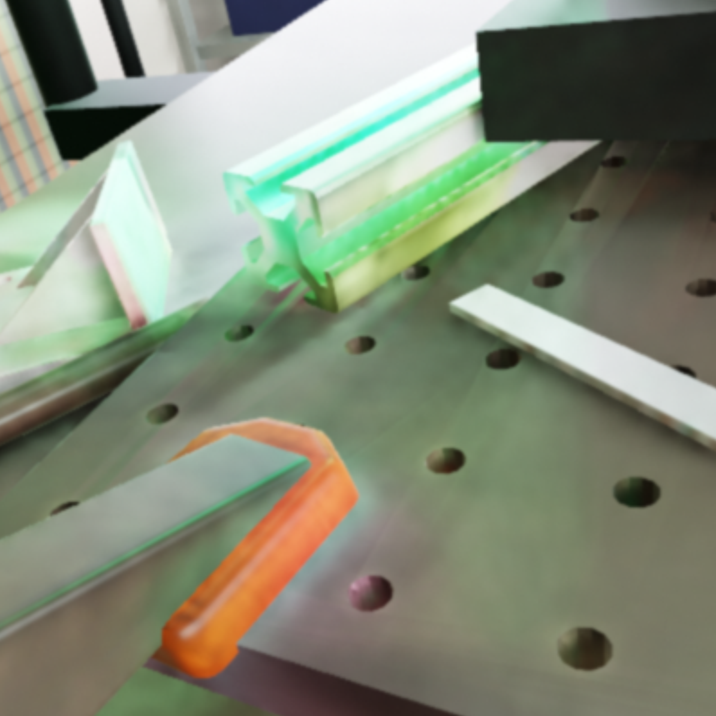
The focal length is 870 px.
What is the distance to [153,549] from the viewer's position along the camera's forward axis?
0.301ft

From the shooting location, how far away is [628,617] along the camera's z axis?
3.73 inches

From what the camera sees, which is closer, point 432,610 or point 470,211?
point 432,610

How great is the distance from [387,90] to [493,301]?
61mm

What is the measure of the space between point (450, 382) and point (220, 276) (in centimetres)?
9.4

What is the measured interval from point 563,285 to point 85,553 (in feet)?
0.324

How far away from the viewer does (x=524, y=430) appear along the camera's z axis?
124 mm

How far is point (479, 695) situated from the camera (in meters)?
0.089

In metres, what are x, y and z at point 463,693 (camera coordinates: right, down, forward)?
(0.011, 0.035, 0.090)

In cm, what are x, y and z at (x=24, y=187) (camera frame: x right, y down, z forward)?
(-40.6, -20.7, 105.0)

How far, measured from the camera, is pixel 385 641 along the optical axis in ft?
0.319

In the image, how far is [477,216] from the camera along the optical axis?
181 mm

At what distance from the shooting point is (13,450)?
0.545 ft

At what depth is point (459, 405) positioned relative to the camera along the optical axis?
0.132m

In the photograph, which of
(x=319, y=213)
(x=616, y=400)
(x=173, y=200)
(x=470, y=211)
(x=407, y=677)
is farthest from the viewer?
(x=173, y=200)

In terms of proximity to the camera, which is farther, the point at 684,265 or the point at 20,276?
the point at 20,276

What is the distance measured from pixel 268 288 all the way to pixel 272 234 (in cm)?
1.4
